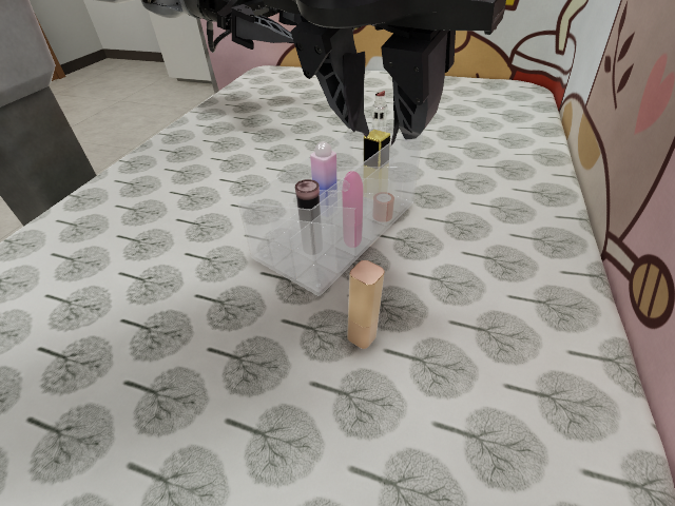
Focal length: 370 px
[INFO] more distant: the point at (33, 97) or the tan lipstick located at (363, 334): The point at (33, 97)
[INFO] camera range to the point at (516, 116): 0.600 metres
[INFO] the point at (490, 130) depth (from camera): 0.567 metres
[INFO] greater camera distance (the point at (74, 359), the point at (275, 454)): The point at (74, 359)
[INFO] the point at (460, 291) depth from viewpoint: 0.333 metres
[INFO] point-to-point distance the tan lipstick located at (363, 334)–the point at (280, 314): 0.081 metres
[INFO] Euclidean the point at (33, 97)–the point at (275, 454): 0.562 metres
